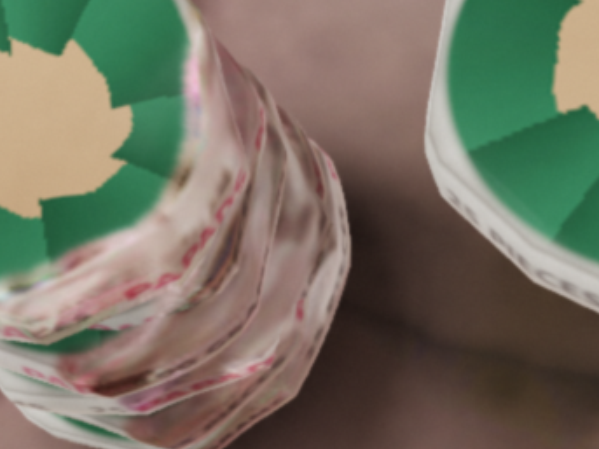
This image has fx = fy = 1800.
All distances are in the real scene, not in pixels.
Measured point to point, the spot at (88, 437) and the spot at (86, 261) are 9.2cm apart.
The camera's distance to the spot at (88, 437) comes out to 44.9cm.
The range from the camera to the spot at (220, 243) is 38.8cm.
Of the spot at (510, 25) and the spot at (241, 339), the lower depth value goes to the spot at (510, 25).
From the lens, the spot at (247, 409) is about 44.3cm away.
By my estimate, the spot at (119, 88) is 39.0cm from the camera.
